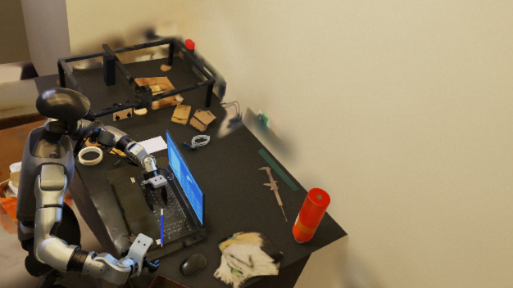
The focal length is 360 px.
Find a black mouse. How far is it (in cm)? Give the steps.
Position in the image: (195, 267)
Endpoints: (180, 273), (203, 257)
Size in pixels = √((203 - 180)² + (273 - 257)²) = 28 px
True size ≈ 9.5 cm
Distance = focal length × true size / size in pixels = 360 × 9.5 / 28 = 122.1 cm
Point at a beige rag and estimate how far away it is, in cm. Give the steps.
Position in the image: (245, 251)
Endpoints: (216, 269), (273, 247)
Size in pixels = √((273 - 216)² + (269 - 247)²) = 61 px
True size ≈ 23.9 cm
Distance = focal length × true size / size in pixels = 360 × 23.9 / 61 = 141.0 cm
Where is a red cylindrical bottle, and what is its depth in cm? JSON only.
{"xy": [310, 204], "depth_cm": 131.7}
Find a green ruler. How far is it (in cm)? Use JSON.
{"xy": [284, 176], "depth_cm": 174.7}
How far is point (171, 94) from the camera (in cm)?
177.1
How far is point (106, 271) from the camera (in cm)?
98.2
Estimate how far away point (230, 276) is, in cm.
128.5
